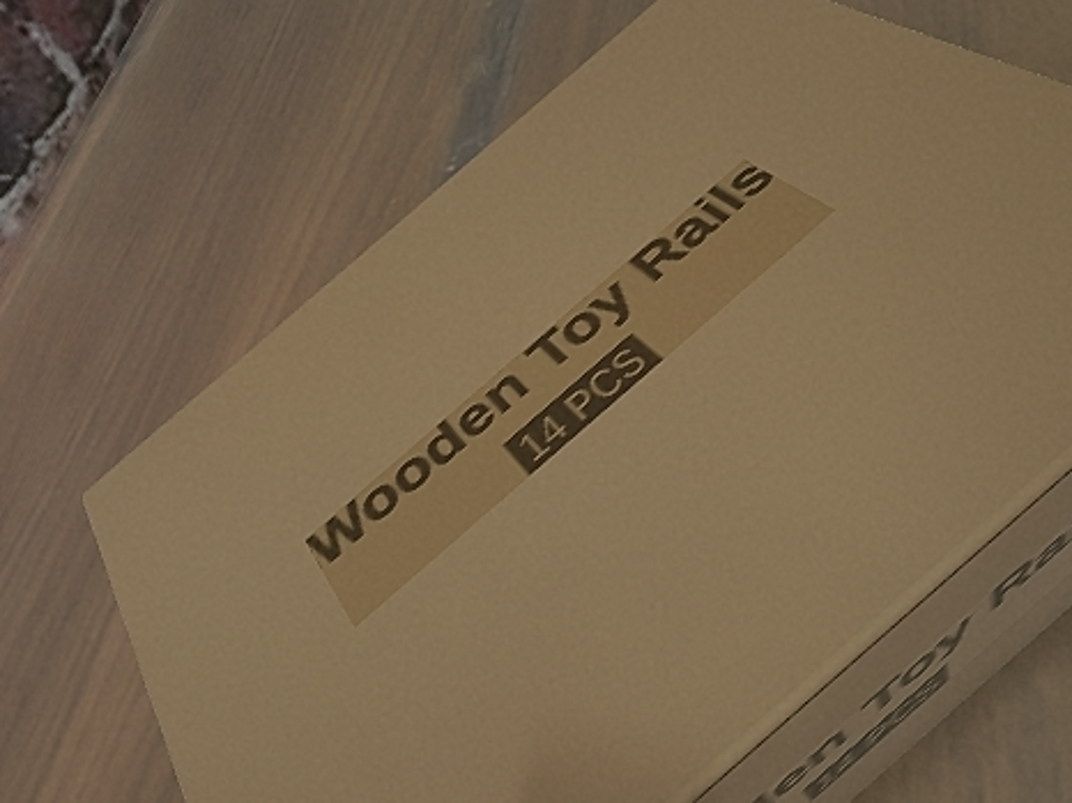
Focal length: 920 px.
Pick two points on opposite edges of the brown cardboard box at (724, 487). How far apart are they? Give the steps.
Actual size ≈ 15.3 cm
Edge pixels: (455, 174), (931, 728)
Size in pixels = √((931 − 455)² + (728 − 174)²) = 730 px
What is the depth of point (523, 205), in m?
0.21
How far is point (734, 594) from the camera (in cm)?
14.0
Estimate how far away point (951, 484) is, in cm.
13.5
